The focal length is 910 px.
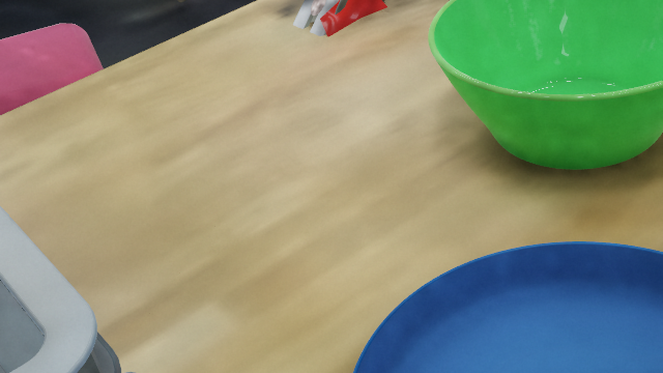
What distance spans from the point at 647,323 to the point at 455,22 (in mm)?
215

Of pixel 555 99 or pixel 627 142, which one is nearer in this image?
pixel 555 99

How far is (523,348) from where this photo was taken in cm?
39.4

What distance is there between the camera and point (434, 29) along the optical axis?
506 mm

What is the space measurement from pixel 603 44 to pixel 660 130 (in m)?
0.093

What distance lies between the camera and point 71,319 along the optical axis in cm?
27.4

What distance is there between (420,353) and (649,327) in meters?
0.099

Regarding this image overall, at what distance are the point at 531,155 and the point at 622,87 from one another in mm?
94

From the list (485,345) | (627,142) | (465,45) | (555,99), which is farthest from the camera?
(465,45)

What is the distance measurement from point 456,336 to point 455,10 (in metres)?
0.210

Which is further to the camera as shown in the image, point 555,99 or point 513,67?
point 513,67

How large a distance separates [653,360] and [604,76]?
223 millimetres

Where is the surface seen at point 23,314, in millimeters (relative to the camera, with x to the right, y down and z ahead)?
(-98, 41, 291)

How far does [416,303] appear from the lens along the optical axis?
40.4cm

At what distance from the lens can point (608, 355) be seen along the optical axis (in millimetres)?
383

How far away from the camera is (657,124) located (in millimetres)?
461

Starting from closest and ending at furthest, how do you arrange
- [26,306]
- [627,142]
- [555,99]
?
[26,306]
[555,99]
[627,142]

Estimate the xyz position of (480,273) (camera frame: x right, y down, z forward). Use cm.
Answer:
(6.8, 3.9, 41.7)

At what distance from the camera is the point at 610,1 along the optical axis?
543 mm

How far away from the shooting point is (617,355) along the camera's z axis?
1.254ft

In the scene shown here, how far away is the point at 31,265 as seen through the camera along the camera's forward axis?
0.299 m

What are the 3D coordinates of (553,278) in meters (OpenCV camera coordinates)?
(0.102, 0.042, 0.420)
